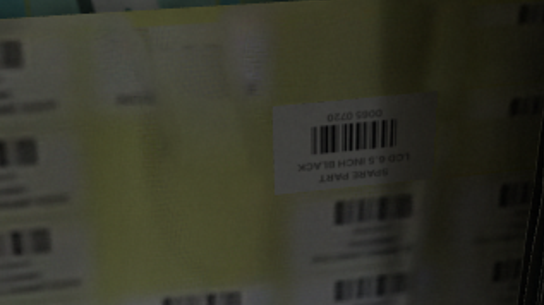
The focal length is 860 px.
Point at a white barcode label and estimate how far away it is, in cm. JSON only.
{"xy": [333, 161], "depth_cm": 19.9}
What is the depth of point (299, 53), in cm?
18.7
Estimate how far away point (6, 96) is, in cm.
18.0
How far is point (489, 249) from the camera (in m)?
0.217
